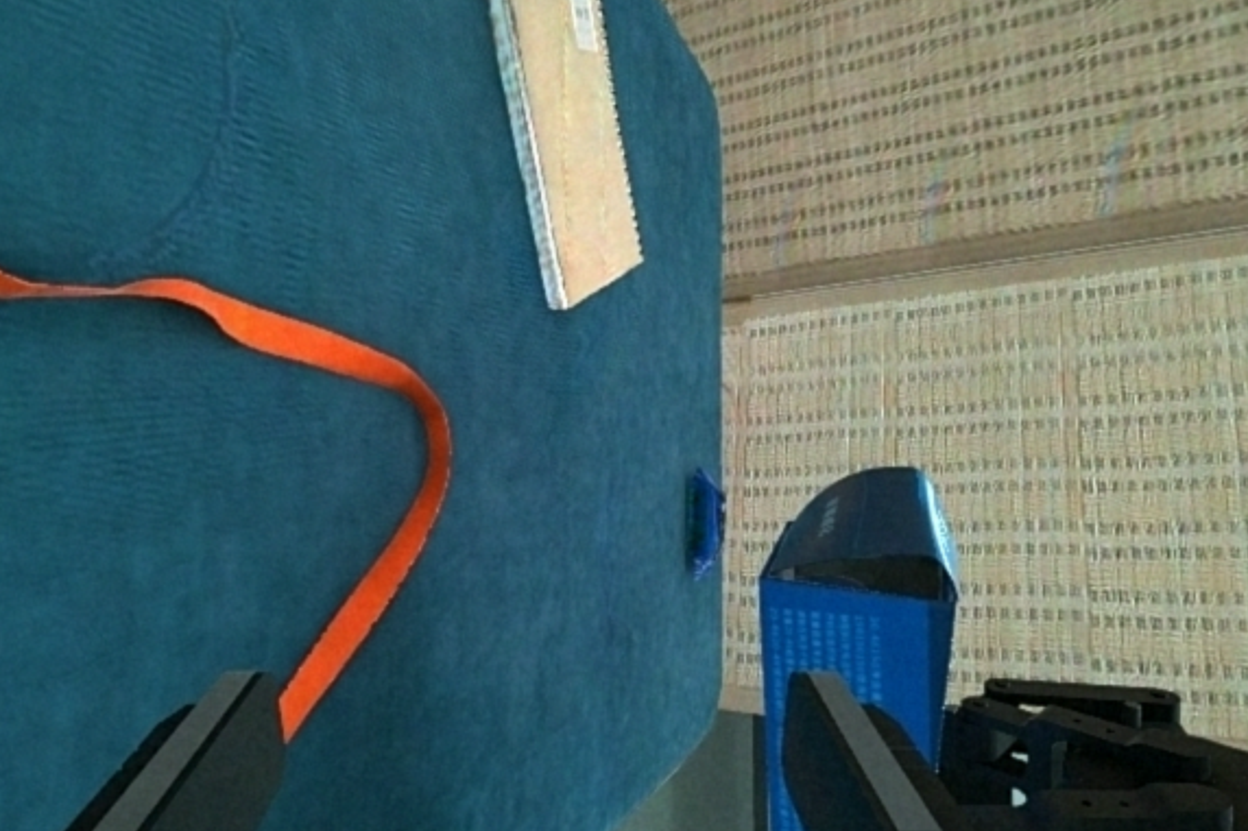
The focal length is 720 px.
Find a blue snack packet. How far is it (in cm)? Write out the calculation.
Position in the image: (699, 544)
Edges: (705, 569), (709, 475)
Size in pixels = √((709 − 705)² + (569 − 475)²) = 94 px
True size ≈ 9.2 cm
Distance from the camera = focal length × true size ÷ size in pixels = 720 × 9.2 ÷ 94 = 70.5 cm
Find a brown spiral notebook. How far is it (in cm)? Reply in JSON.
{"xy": [598, 247], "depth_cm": 50.5}
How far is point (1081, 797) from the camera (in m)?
0.20
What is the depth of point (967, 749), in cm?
25.9
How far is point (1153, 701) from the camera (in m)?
0.25
